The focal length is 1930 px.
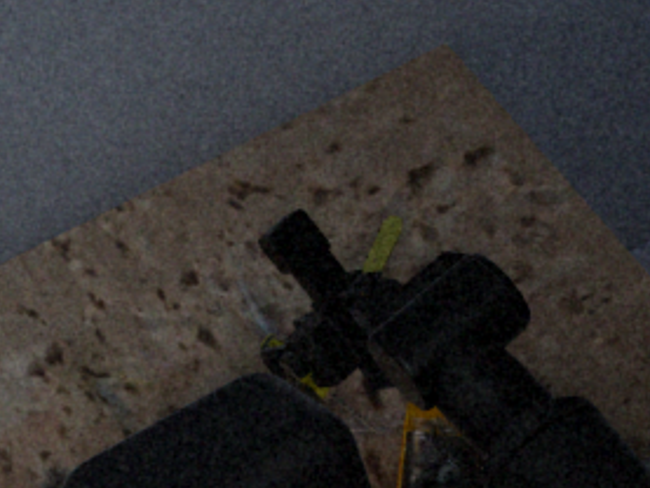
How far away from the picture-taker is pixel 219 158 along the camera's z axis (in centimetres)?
201.5

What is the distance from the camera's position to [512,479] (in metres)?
1.178

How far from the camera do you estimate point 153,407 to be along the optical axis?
1850 mm

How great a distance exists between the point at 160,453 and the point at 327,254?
26.64 inches

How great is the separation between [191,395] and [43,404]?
14.2 centimetres

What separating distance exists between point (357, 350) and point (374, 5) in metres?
0.431

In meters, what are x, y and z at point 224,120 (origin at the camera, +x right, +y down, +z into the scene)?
(-0.103, -0.126, 1.973)

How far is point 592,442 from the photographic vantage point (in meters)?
1.172

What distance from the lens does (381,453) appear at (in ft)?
5.997

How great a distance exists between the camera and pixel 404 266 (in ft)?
6.391

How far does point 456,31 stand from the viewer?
6.918 ft

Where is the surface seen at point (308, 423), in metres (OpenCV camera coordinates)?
(-0.009, 0.095, 1.017)

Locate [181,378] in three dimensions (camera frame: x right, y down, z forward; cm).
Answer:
(-13.9, 13.1, 186.7)

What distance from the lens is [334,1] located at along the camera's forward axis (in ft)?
6.323

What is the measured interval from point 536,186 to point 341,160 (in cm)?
20.4

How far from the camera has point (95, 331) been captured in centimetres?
189.4
